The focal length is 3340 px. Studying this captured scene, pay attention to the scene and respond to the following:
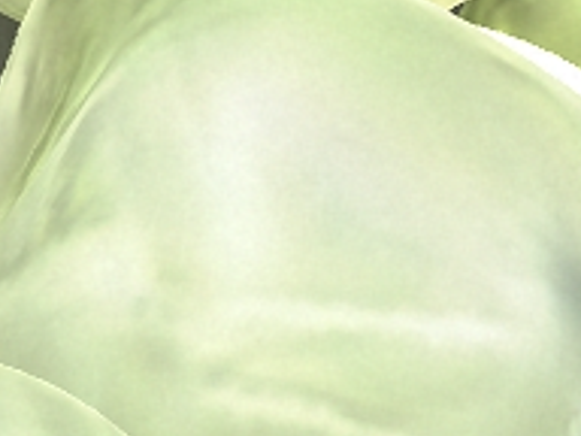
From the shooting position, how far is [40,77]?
0.482 meters

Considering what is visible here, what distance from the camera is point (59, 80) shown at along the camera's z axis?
0.477 meters

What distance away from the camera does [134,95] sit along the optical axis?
0.438 metres

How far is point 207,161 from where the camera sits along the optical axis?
0.431m

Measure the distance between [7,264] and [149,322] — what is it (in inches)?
1.06

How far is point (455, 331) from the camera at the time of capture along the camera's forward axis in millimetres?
439

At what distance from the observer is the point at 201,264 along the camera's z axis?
429 millimetres

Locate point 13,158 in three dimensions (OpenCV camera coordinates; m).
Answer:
(-0.040, -0.008, 0.479)

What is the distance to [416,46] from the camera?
46.2cm

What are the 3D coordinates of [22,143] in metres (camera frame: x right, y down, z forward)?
(-0.038, -0.011, 0.479)

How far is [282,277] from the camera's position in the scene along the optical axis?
1.412ft

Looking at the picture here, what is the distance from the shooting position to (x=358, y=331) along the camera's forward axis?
0.433m

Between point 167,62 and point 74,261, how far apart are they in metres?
0.030

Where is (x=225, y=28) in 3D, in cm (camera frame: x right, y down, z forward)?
(-0.9, -2.5, 44.9)
